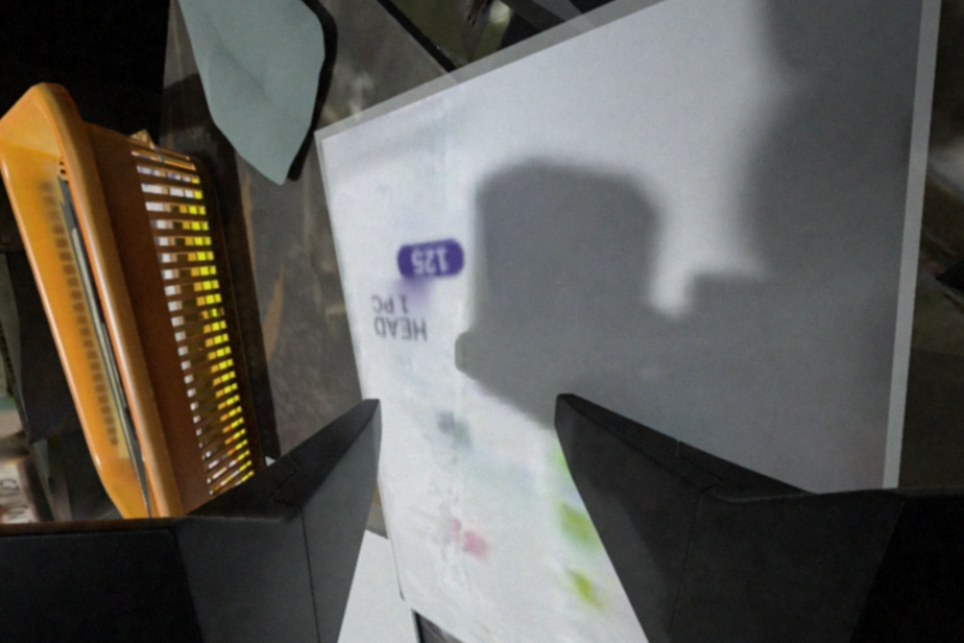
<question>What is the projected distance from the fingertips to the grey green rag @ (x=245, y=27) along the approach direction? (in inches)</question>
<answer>About 3.0 in, forward only.</answer>
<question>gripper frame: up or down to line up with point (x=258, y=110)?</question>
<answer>You'd move up.</answer>
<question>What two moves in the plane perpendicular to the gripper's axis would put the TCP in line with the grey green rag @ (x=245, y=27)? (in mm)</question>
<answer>You'd move 76 mm left and 117 mm up.</answer>
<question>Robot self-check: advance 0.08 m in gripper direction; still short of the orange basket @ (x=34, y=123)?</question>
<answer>yes</answer>
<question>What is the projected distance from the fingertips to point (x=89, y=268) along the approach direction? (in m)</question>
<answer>Estimated 0.110 m.</answer>
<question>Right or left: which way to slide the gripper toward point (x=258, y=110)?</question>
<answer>Left for point (x=258, y=110).</answer>
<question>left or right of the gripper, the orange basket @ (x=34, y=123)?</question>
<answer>Going by the photo, left.</answer>
